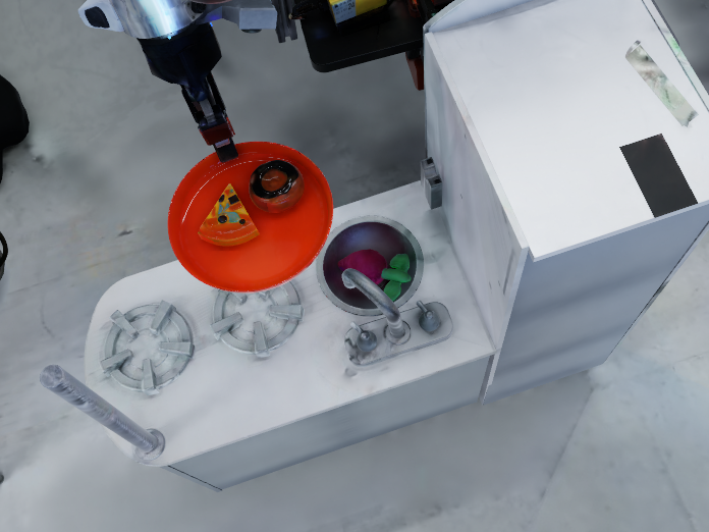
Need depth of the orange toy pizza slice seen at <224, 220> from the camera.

Somewhere near 0.88 m.

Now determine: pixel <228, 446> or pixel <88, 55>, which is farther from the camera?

Pixel <88, 55> is deeper.

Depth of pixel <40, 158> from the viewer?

Close to 1.89 m.

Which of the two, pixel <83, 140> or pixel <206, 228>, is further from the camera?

Pixel <83, 140> is further.

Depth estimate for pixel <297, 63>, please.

1.92 m or so.

